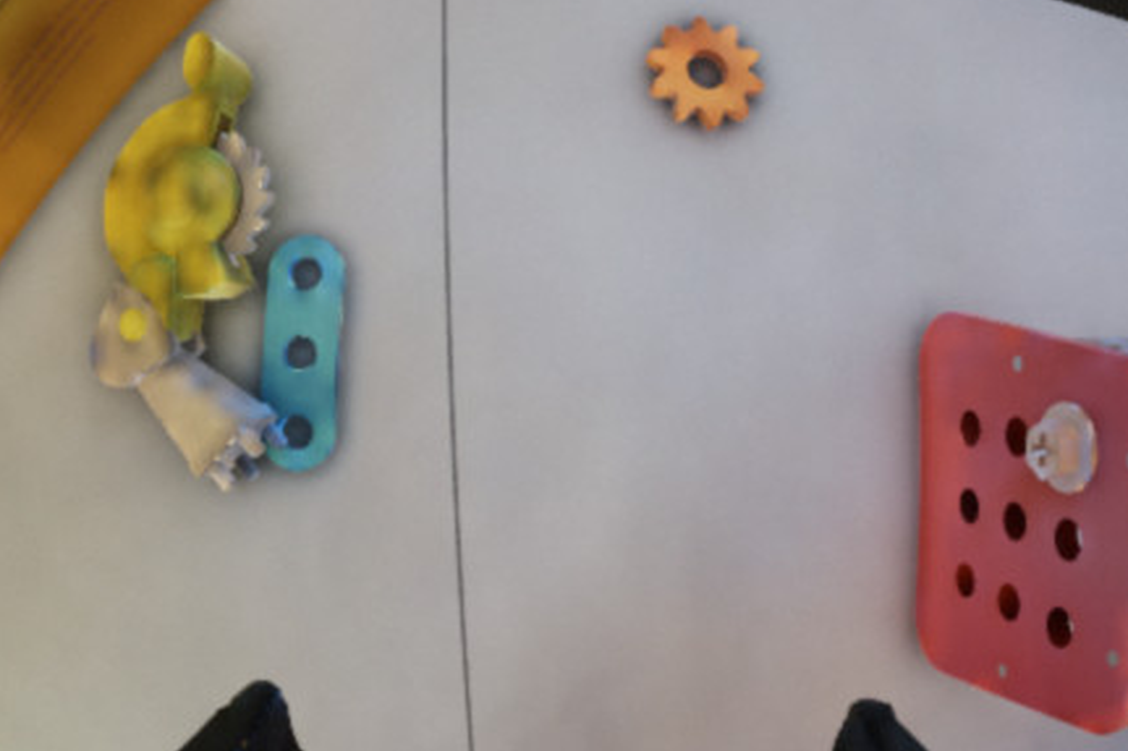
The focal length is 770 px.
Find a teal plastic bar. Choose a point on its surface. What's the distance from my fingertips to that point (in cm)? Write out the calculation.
Where the fingertips would meet: pixel (566, 733), depth ≈ 9.4 cm
Teal plastic bar: pixel (315, 317), depth ≈ 32.2 cm
Ahead = object depth − fingertip depth = 32.2 − 9.4 = 22.8 cm
Right of the fingertips ≈ -10.1 cm
Down from the fingertips ≈ -8.5 cm
Total distance = √(ahead² + right² + down²) = √(22.8² + (-10.1)² + (-8.5)²) = 26.3 cm
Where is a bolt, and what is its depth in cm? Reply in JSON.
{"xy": [1066, 427], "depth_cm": 22.6}
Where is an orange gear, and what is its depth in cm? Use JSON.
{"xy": [726, 98], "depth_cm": 32.2}
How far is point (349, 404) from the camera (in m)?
0.33
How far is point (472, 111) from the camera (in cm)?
32.6
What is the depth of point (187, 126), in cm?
28.6
